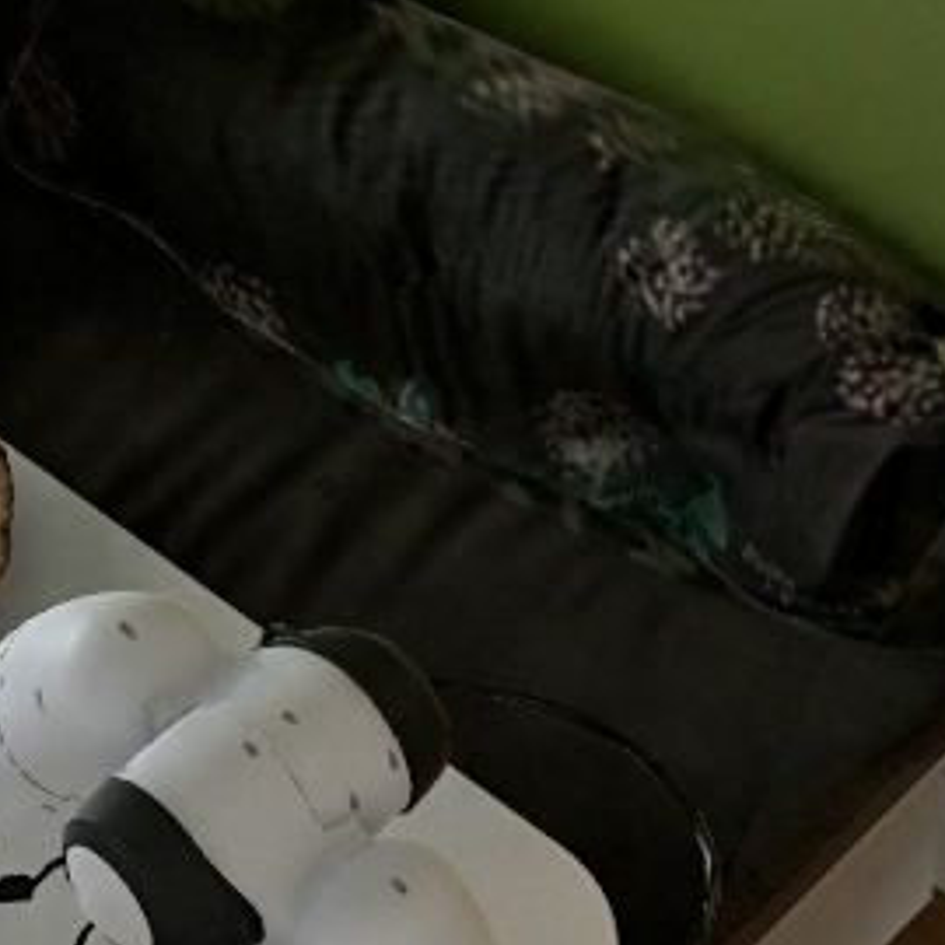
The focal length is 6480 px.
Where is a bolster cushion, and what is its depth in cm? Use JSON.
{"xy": [523, 218], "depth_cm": 450.9}
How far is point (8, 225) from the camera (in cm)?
473.3
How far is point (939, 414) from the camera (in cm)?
438.2
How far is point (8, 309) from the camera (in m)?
4.688
